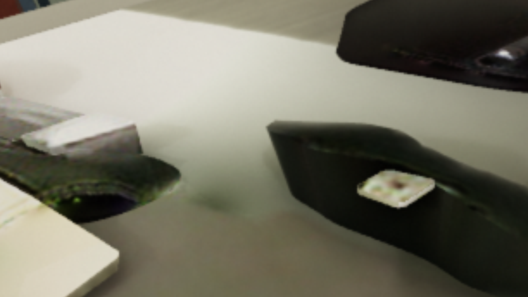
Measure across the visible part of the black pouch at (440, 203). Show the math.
Physical size ≈ 3.2 cm
Endpoints: (418, 256), (460, 160)
Size in pixels = √((460 − 418)² + (256 − 160)²) = 105 px
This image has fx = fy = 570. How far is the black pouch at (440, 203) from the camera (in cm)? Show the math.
Depth = focal length × physical size / size in pixels = 570 × 3.2 / 105 = 17.4 cm
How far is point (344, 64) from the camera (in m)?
0.290
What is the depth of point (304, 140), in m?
0.182
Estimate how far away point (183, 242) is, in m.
0.199
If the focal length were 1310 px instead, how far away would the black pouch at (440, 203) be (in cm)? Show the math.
Depth = focal length × physical size / size in pixels = 1310 × 3.2 / 105 = 39.9 cm
